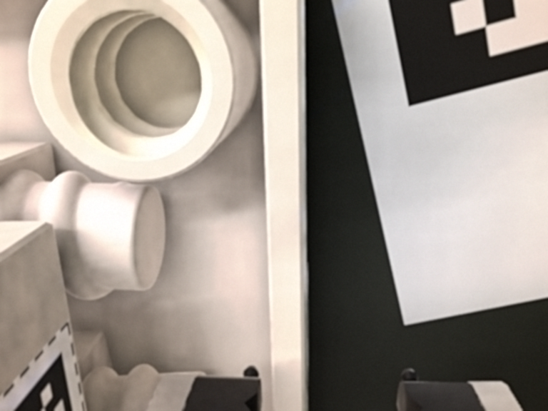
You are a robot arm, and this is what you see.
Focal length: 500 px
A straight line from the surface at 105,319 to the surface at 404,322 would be 7 cm long.
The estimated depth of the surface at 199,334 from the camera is 12 cm.
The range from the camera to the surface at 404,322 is 12 cm.
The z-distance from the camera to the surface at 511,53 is 10 cm.
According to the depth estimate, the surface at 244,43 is 9 cm from the camera.
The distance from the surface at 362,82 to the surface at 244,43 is 3 cm.
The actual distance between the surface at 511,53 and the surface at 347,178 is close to 4 cm.
